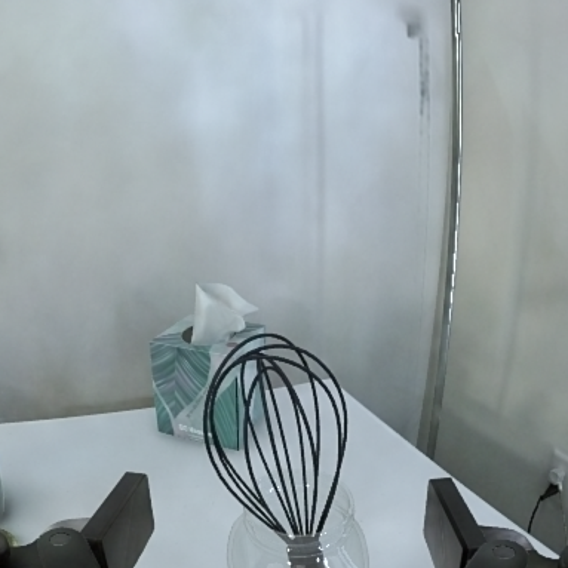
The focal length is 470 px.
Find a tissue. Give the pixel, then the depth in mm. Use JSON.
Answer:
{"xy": [215, 325], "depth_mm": 581}

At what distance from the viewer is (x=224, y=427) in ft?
1.821

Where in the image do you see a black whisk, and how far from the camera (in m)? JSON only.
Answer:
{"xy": [255, 352], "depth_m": 0.207}

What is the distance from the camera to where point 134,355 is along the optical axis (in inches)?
32.89

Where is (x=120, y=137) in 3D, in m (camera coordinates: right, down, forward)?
(-0.276, -0.243, 0.734)

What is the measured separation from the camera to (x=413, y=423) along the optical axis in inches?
45.88

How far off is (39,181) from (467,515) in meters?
0.780

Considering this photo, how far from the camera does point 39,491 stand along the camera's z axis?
1.464ft

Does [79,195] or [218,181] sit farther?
[218,181]

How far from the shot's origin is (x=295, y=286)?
3.056ft

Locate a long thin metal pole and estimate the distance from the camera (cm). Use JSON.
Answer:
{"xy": [457, 67], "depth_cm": 55.7}

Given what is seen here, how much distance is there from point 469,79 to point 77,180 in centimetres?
81.5

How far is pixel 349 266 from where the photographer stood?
0.968 m

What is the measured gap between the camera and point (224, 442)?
56.1 cm

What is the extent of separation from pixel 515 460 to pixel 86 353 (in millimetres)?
880

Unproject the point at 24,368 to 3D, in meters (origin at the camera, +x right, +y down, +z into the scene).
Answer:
(-0.469, 0.154, 0.757)

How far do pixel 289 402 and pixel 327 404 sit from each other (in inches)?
2.16

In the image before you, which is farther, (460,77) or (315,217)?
(315,217)

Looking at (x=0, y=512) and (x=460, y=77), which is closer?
(x=0, y=512)

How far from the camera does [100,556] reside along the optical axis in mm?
95
